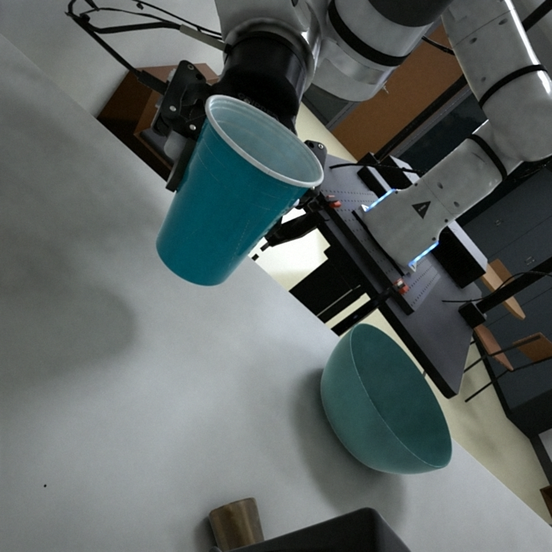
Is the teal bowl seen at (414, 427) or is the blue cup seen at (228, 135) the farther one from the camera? the teal bowl
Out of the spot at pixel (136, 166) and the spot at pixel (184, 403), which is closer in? the spot at pixel (184, 403)
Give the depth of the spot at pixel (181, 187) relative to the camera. about 30.5 centimetres
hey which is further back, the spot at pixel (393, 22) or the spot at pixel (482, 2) the spot at pixel (482, 2)
